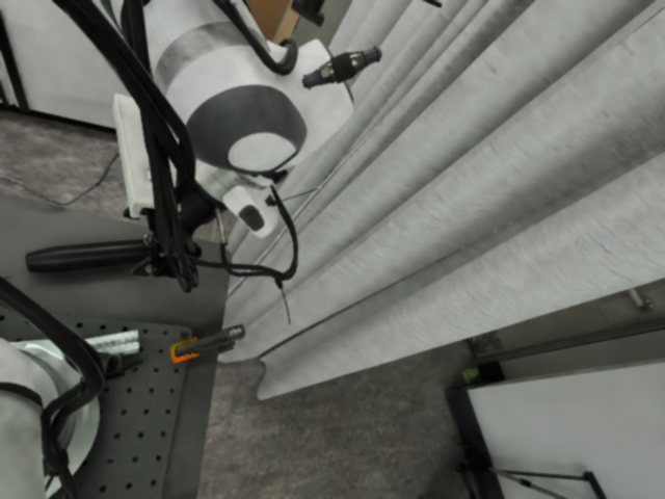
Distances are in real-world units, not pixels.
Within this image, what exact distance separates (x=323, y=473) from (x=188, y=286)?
1.443 m

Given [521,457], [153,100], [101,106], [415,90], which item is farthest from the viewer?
[521,457]

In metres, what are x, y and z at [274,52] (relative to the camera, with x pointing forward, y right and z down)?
(0.221, -0.042, -0.144)

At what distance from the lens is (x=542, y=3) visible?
0.278 meters

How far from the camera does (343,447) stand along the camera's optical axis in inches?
53.05

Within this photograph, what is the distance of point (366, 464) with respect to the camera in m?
1.364

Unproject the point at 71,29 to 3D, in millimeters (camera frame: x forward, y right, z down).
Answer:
(1034, -897, -754)

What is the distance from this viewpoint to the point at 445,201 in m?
0.407

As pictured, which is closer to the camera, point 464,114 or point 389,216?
point 464,114

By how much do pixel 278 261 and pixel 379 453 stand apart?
121.5 cm

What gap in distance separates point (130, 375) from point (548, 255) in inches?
21.16

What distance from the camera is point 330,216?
21.80 inches

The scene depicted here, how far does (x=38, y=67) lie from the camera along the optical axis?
1117mm

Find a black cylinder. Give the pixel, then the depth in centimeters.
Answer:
(109, 254), 43.3 centimeters

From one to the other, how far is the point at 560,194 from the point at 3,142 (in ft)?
6.162

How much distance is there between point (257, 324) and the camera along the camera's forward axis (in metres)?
0.882

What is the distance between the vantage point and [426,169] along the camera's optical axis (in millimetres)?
450

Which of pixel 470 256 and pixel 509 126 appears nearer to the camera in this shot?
pixel 509 126
